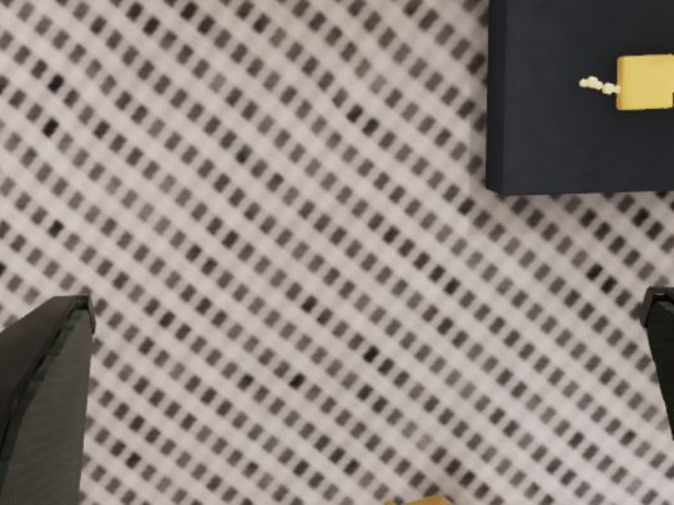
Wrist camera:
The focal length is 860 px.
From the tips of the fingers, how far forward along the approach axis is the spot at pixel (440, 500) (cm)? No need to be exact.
2cm
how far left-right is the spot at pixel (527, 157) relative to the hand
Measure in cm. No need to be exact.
3cm to the right
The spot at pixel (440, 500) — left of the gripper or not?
No
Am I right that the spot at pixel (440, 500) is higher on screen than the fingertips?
No
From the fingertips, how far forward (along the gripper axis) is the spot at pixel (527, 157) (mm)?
44mm
